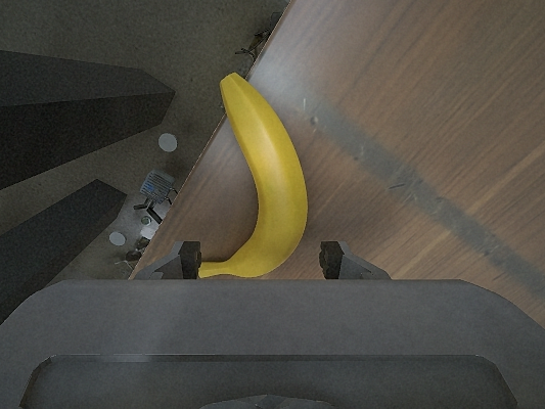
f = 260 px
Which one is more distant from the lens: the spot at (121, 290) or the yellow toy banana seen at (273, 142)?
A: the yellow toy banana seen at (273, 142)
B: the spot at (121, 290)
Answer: A
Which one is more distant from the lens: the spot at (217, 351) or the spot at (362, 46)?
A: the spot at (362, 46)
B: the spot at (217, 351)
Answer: A
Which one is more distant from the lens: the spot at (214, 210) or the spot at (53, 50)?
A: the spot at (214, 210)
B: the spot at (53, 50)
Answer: B
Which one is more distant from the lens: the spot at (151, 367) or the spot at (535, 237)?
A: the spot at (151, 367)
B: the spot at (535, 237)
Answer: B
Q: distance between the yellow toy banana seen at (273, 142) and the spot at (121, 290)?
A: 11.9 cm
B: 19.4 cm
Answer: A
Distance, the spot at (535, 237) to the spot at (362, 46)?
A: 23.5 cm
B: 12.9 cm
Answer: A
